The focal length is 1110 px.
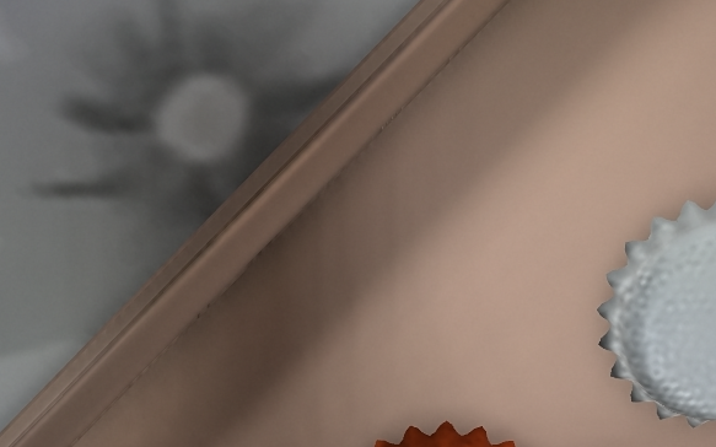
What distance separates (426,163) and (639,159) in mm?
27

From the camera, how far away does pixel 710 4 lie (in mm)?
135

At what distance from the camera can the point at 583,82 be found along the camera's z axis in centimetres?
13.6

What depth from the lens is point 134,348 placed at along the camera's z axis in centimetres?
11.6

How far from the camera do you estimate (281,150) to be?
9.7 cm

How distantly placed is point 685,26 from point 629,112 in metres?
0.012

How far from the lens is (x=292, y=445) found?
0.479ft

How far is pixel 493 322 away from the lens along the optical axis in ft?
0.470

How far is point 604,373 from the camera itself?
0.146m

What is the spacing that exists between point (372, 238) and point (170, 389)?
0.033 metres

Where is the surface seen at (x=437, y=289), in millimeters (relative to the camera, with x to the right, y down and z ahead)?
(10, 8, 142)

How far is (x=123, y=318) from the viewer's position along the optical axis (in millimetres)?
100

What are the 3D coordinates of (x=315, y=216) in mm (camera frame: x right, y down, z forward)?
(-5, -1, 139)

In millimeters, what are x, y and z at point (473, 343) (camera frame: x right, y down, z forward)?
(15, 16, 144)

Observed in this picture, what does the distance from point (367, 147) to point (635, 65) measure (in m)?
0.035

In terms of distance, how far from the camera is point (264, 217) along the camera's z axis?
0.379 ft

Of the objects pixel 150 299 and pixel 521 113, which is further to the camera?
pixel 521 113

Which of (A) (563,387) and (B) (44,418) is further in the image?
(A) (563,387)
